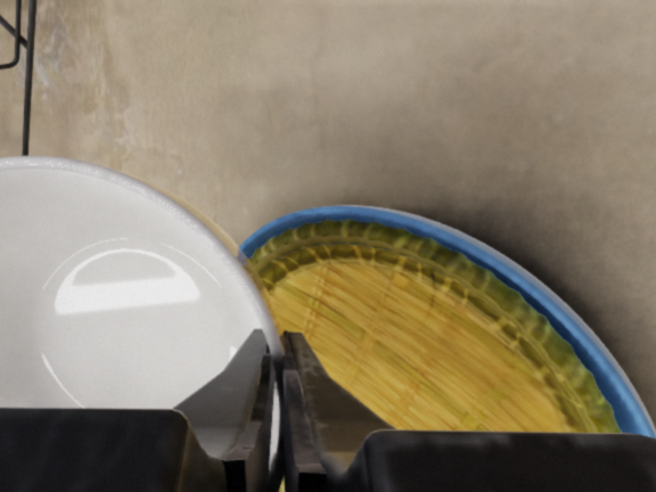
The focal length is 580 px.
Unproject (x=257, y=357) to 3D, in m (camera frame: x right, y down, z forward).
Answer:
(-0.015, 0.023, 0.120)

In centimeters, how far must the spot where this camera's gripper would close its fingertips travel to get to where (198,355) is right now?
4.8

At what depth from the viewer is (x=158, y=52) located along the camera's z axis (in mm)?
279

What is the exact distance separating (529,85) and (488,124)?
0.02 m

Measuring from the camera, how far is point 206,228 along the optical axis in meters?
0.12

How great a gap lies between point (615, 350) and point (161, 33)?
23.3 centimetres

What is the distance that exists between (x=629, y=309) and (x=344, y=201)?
109 millimetres

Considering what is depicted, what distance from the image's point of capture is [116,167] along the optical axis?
1.102 feet

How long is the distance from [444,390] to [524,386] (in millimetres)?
36

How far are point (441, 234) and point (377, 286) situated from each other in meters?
0.05

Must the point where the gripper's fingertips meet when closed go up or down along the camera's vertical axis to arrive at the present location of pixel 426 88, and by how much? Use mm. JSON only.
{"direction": "up", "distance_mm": 74}

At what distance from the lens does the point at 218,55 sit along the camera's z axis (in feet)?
0.84

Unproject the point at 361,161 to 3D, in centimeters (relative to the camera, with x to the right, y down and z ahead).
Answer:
(1.3, -3.3, 22.9)

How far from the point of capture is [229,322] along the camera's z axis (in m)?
0.18

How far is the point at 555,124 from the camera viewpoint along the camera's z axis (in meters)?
0.18

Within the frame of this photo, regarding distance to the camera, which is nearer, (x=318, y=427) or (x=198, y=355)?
(x=318, y=427)

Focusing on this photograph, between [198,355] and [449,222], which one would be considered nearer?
[198,355]

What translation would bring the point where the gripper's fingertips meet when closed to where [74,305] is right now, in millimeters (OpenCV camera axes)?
(-69, 0, 36)

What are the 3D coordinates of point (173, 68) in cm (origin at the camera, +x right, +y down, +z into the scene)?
(-7.5, -8.6, 27.7)

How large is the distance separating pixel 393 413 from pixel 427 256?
0.09 meters

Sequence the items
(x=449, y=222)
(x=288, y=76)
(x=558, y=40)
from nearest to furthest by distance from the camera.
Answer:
1. (x=558, y=40)
2. (x=449, y=222)
3. (x=288, y=76)

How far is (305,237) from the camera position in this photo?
21.8cm

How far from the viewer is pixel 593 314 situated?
0.20 m

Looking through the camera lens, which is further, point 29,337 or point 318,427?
point 29,337

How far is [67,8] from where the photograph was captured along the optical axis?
0.31m

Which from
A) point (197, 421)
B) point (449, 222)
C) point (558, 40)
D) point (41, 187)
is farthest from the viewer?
point (449, 222)

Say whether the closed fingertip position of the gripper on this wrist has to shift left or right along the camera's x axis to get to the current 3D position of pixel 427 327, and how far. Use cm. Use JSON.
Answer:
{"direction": "right", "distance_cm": 4.9}
